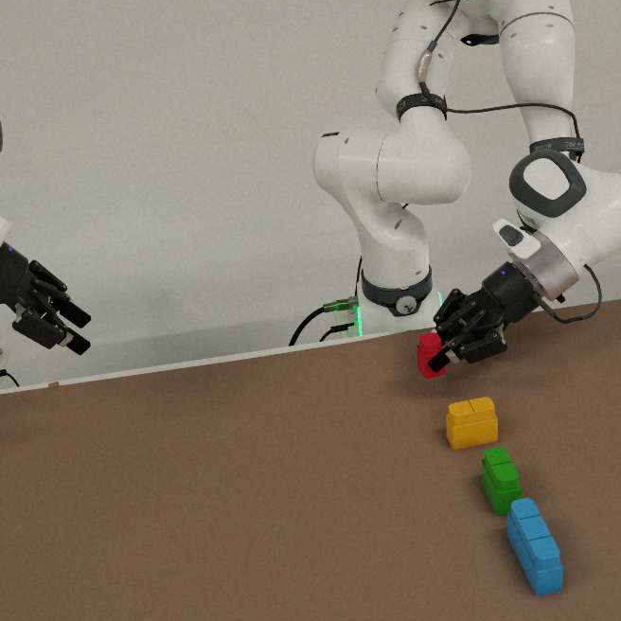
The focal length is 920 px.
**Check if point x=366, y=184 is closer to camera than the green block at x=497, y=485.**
No.

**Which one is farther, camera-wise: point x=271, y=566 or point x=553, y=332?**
Point x=553, y=332.

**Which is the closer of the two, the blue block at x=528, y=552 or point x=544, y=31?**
The blue block at x=528, y=552.

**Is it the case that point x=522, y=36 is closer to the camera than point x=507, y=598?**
No.

